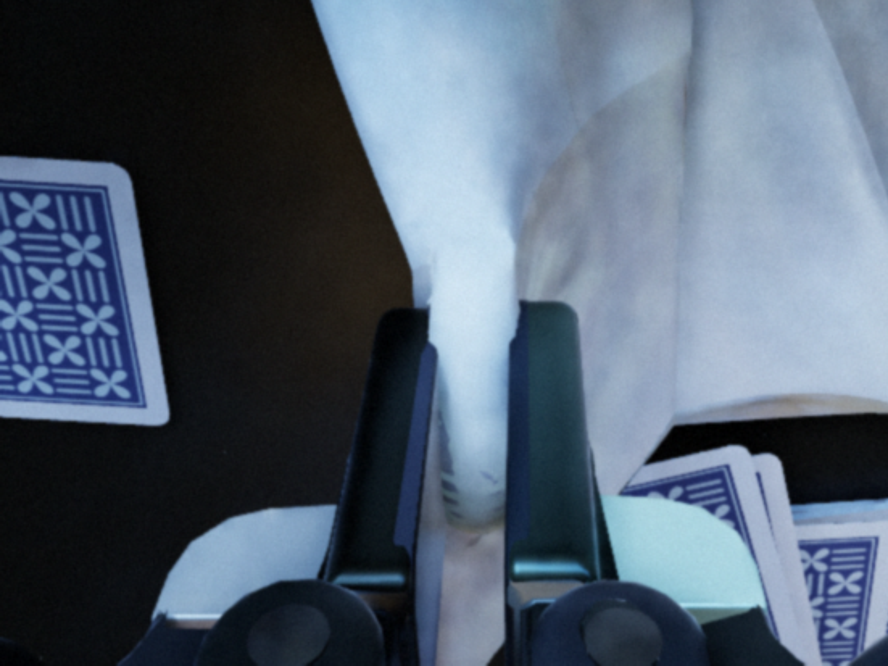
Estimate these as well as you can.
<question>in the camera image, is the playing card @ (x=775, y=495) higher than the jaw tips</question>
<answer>no</answer>
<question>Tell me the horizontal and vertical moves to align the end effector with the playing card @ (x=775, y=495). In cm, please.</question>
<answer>right by 6.0 cm and down by 8.6 cm</answer>
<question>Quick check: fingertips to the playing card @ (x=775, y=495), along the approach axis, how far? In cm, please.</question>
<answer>around 7.2 cm</answer>
